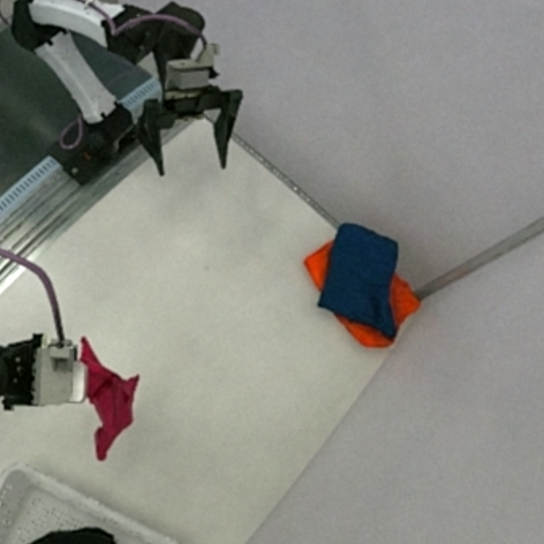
**For my depth test, please say which of the spot at [99, 112] and the spot at [397, 326] is the farther object.**
spot at [397, 326]

**What's the distance to the spot at [360, 334] from the camera position, in centimeters? Digits only.**
115.1

**Tell me which of the spot at [52, 460] and the spot at [102, 219] sits nearer to the lens.**
spot at [52, 460]

**distance from the spot at [52, 460] to the spot at [397, 326], in centimeters? Digits only.**
79.9

**distance from camera to the spot at [327, 274], in centimeters? Digits only.**
115.7

